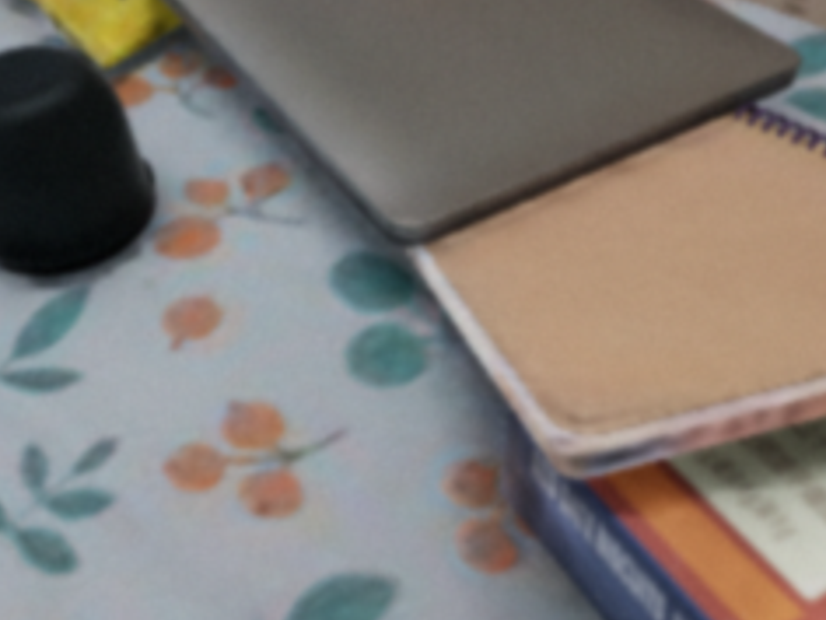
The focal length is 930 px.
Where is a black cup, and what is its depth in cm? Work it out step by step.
Position in the image: (40, 152)
Opposite edges: (9, 49), (78, 255)
Span in the image = √((78 − 9)² + (255 − 49)²) = 217 px
True span ≈ 8.5 cm
Distance = focal length × true span ÷ span in the image = 930 × 8.5 ÷ 217 = 36.4 cm
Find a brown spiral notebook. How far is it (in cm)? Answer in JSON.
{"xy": [799, 232], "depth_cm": 28.7}
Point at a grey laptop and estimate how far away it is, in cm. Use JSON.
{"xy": [369, 19], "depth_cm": 41.7}
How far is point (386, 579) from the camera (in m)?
0.288
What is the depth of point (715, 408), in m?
0.229
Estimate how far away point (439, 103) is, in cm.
37.1
